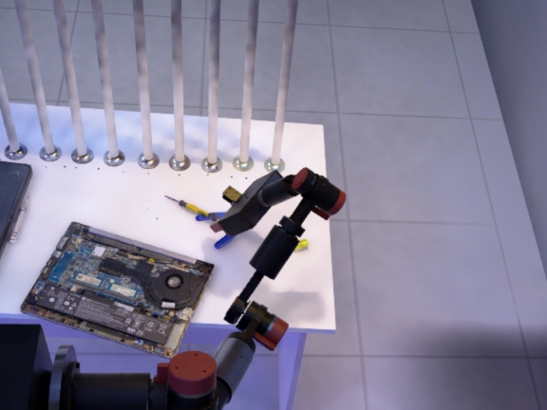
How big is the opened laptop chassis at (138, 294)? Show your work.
Actual span ~ 33.5 cm
Endpoints: (45, 265), (194, 313)
Apparent span = sqrt((194 - 45)**2 + (313 - 265)**2) = 157 px
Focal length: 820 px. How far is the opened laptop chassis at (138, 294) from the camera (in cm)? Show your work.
Depth = focal length * actual span / apparent span = 820 * 33.5 / 157 = 175.0 cm
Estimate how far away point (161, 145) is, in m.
2.005
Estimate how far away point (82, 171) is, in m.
1.928
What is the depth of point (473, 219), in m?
3.320
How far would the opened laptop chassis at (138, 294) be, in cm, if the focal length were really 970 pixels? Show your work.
Depth = focal length * actual span / apparent span = 970 * 33.5 / 157 = 207.0 cm
